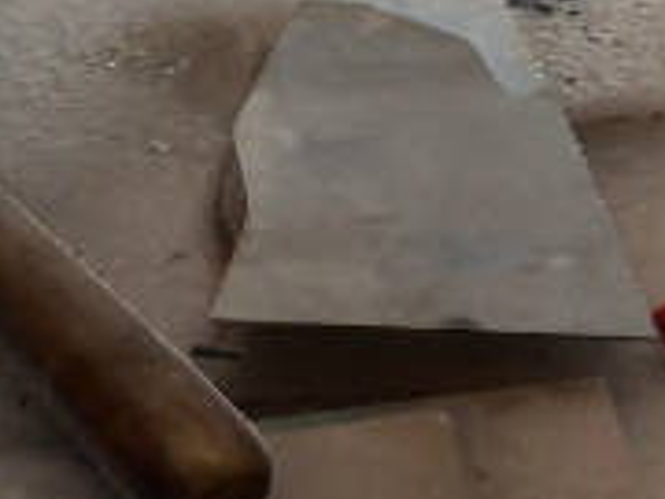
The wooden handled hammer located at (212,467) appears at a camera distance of 30.6 centimetres.
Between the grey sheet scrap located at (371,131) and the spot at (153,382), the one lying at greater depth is the grey sheet scrap located at (371,131).
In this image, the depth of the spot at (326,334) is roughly 38.6 centimetres.
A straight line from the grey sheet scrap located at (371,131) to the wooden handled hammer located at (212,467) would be 15.1 centimetres long.
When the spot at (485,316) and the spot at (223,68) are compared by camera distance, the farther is the spot at (223,68).
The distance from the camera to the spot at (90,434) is 32.4 centimetres.
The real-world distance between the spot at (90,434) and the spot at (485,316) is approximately 10.0 centimetres.
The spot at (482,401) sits 35.0 centimetres from the camera.
